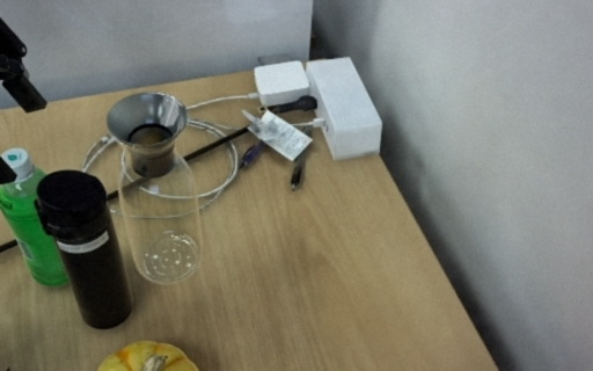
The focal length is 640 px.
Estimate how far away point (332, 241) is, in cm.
88.1
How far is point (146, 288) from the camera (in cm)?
81.9
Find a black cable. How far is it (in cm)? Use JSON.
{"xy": [202, 150], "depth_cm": 96.7}
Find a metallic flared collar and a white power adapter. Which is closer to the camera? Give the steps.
Metallic flared collar: at (145, 111), depth ≈ 68.9 cm
White power adapter: at (286, 77), depth ≈ 105.5 cm
Depths: 68.9 < 105.5
Closer: metallic flared collar
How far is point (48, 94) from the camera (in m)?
1.07
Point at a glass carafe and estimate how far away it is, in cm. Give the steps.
Location: (158, 247)
Endpoints: (121, 208), (196, 195)
Apparent size = √((196 - 121)² + (208 - 195)²) = 76 px
True size ≈ 8.6 cm
Distance = focal length · true size / apparent size = 640 · 8.6 / 76 = 72.4 cm
